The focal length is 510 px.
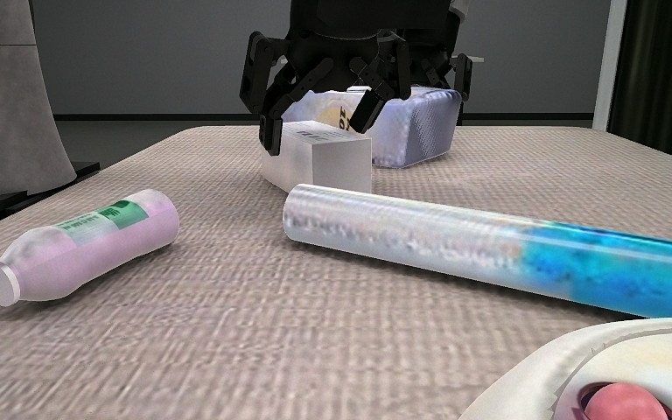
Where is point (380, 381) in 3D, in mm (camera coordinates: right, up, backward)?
(19, -75, -222)

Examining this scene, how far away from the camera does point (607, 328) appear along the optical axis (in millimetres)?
172

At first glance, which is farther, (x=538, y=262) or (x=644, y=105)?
(x=644, y=105)

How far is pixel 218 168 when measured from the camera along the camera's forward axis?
0.603 m

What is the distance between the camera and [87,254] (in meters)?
0.294

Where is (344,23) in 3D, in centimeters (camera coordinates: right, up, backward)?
(0.5, 12.0, -32.7)

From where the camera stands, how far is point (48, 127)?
20.59 inches

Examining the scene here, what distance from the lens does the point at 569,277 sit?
0.269 m

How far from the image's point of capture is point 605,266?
0.852 feet

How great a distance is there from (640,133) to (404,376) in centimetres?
108.0

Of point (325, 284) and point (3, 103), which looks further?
point (3, 103)

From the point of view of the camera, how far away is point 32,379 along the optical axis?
226 millimetres

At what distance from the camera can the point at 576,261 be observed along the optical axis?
26.6 cm

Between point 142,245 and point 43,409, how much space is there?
14.1 centimetres

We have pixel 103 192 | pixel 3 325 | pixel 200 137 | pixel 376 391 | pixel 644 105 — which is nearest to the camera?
pixel 376 391

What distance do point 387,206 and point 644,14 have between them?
99.7cm

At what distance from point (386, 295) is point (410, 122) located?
1.036ft
